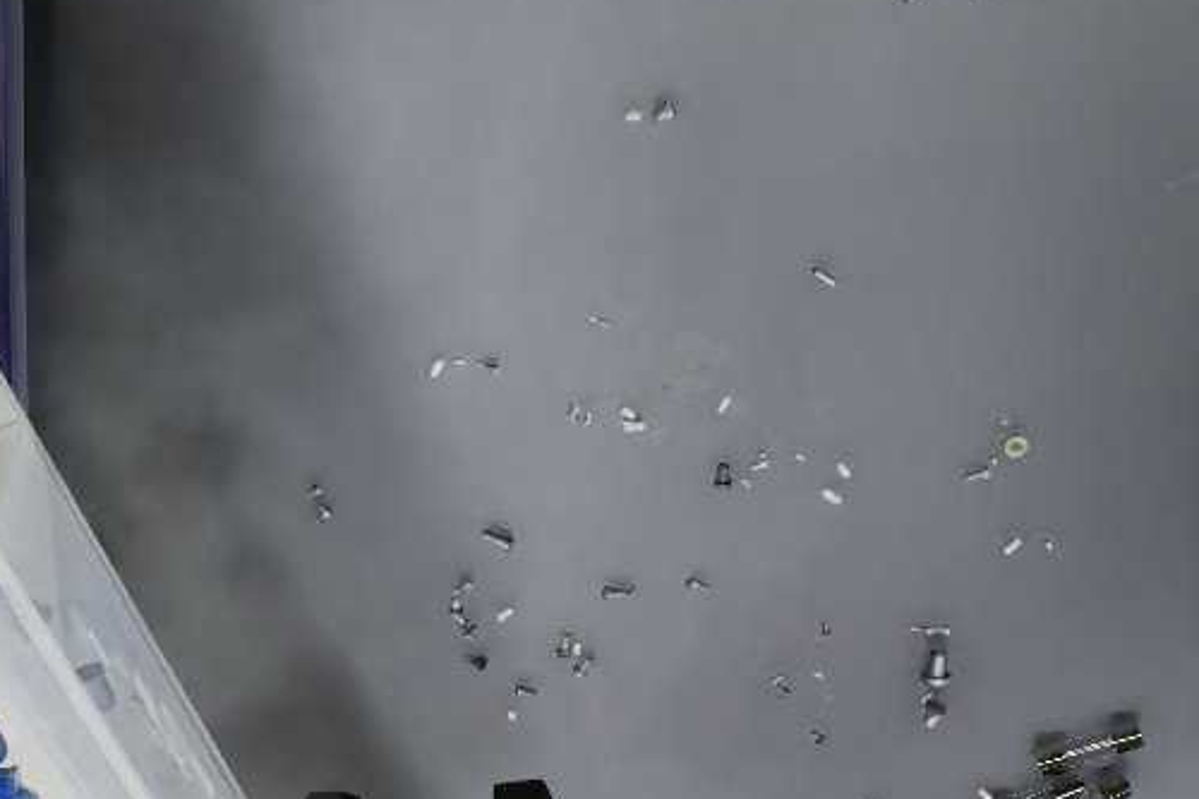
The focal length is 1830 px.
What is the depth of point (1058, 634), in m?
0.331
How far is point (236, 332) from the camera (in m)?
0.295
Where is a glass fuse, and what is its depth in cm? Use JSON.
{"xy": [1130, 737], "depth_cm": 33.6}
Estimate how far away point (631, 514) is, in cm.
31.6
